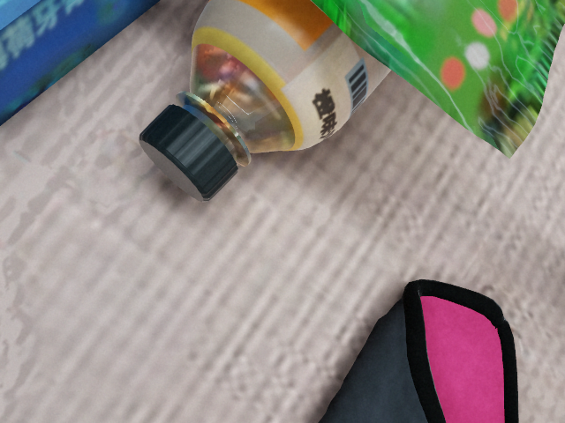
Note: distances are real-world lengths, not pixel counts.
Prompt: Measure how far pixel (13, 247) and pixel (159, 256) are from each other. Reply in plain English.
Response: Measured point to point, pixel (13, 247) and pixel (159, 256) are 51 millimeters apart.

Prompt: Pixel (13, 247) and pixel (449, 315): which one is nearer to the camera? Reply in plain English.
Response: Comparing pixel (13, 247) with pixel (449, 315), the nearer to the camera is pixel (13, 247).

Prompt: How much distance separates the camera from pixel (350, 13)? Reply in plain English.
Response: Seen from the camera, pixel (350, 13) lies at a depth of 130 millimeters.

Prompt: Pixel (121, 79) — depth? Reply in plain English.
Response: Looking through the camera, pixel (121, 79) is about 196 millimeters away.

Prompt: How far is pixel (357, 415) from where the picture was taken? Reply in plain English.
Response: Pixel (357, 415) sits 179 millimeters from the camera.

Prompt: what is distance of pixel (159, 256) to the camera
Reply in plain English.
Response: Measured from the camera, pixel (159, 256) is 191 millimeters away.

